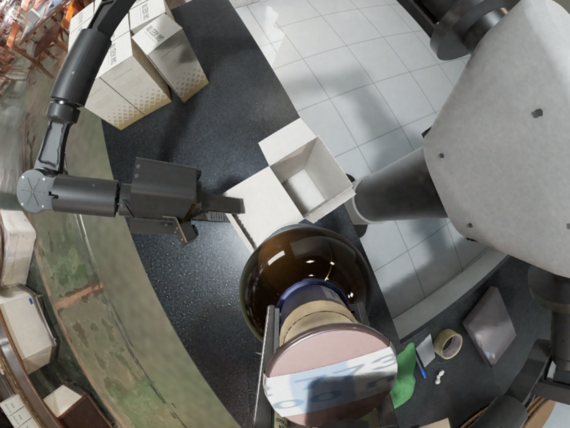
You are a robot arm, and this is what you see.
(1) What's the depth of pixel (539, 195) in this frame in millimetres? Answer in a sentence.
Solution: In this image, the depth of pixel (539, 195) is roughly 144 mm.
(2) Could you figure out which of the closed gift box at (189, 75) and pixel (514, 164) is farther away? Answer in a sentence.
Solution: Between the closed gift box at (189, 75) and pixel (514, 164), the one lying at greater depth is the closed gift box at (189, 75).
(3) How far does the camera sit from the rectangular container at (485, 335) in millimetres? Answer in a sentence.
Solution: In camera coordinates, the rectangular container at (485, 335) has a depth of 593 mm.
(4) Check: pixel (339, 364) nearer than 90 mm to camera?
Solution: yes
